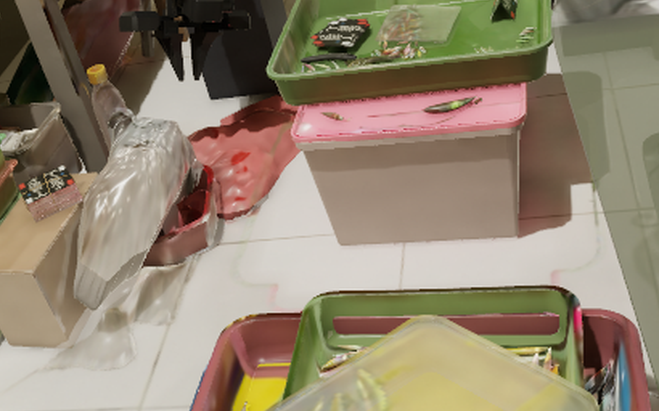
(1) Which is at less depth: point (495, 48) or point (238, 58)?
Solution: point (495, 48)
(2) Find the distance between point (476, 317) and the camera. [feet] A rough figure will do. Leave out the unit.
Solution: 3
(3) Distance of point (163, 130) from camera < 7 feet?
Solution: yes
